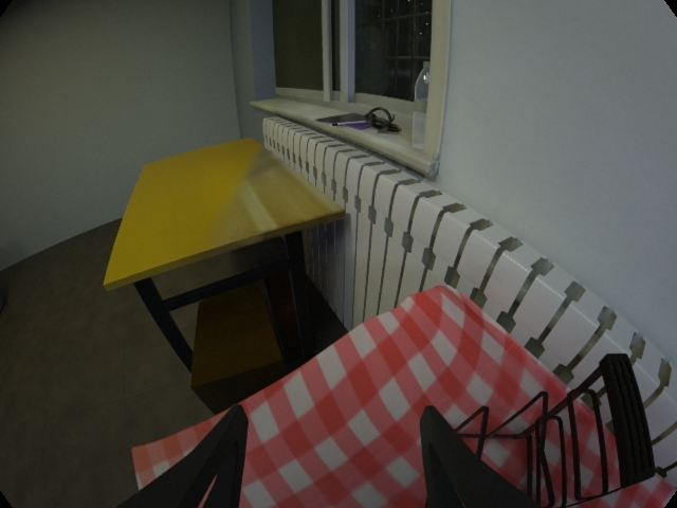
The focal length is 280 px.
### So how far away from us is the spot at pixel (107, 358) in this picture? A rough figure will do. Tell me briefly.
It's about 44 inches away.

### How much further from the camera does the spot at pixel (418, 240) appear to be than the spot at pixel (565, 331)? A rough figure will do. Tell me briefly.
Approximately 11 inches.

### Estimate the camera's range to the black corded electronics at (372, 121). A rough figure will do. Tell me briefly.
Estimated at 29 inches.

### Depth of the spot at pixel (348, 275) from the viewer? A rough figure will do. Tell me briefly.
About 38 inches.

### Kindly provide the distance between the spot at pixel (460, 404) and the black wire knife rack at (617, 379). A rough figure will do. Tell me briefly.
Close to 9 inches.

